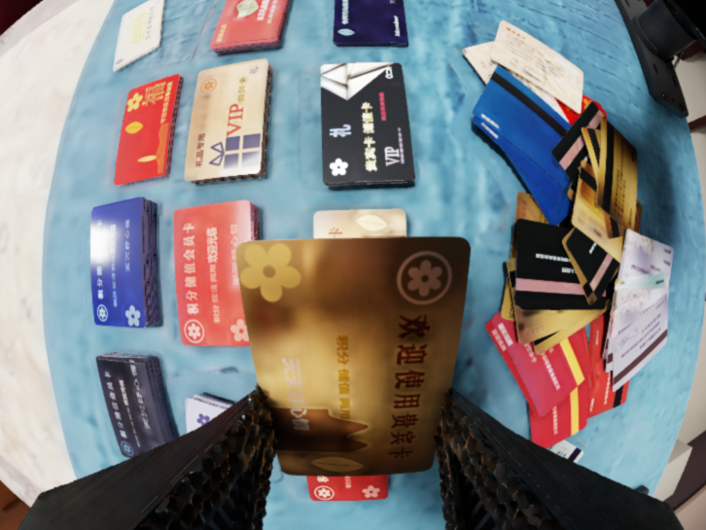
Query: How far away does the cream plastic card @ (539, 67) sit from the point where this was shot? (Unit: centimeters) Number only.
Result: 17.9
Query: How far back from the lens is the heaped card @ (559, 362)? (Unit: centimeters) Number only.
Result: 17.3
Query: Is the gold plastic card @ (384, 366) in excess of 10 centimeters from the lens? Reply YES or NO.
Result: NO.
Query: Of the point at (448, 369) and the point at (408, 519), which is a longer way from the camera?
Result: point at (408, 519)
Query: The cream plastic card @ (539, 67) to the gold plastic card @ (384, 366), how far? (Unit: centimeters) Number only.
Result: 24.9
